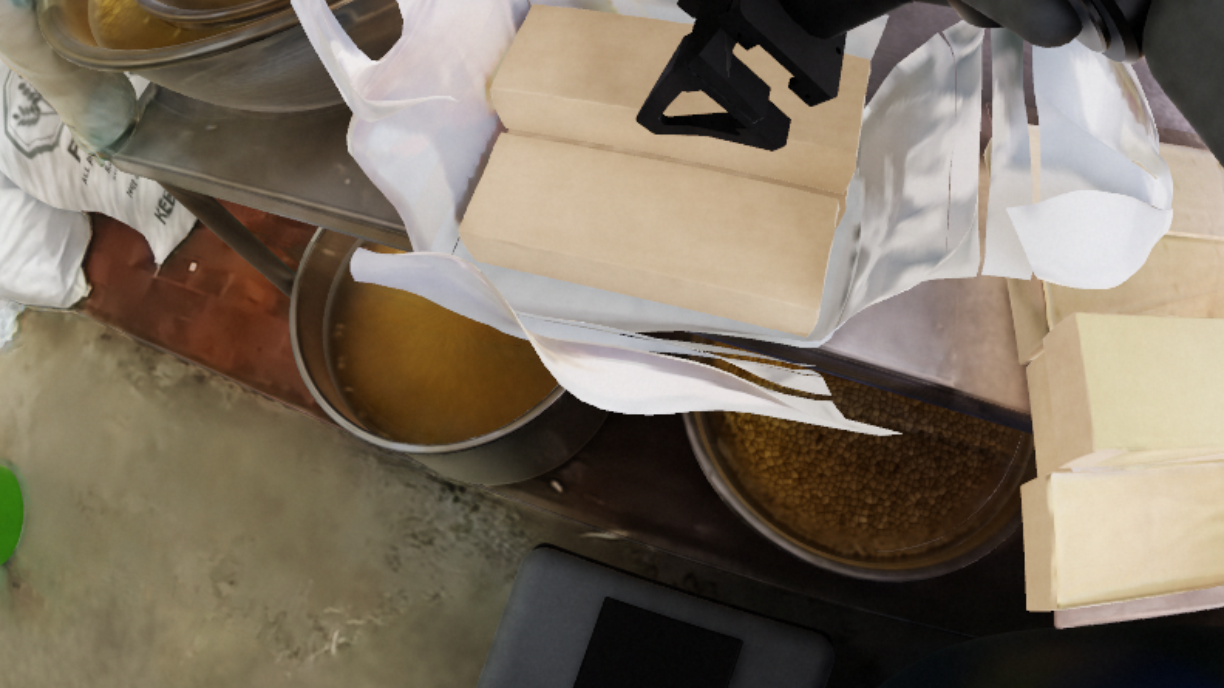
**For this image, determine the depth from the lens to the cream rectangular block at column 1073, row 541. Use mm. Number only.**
338

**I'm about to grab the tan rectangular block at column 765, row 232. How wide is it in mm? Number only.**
85

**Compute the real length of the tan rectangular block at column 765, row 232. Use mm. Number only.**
218

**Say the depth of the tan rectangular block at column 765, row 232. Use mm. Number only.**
412

